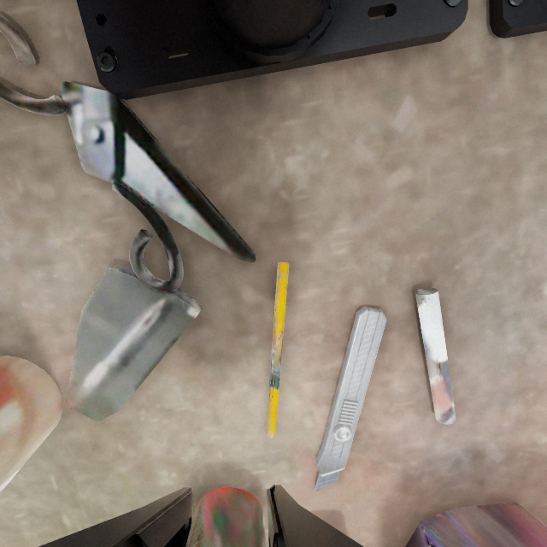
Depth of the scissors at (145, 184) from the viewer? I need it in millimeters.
186 mm.
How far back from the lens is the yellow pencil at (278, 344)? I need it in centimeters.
21 cm.
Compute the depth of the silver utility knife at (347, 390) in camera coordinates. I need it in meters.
0.22 m.
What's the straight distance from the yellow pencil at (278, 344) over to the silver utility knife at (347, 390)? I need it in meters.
0.06 m.
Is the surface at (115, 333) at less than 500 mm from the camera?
Yes.
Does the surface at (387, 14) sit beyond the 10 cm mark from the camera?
Yes.
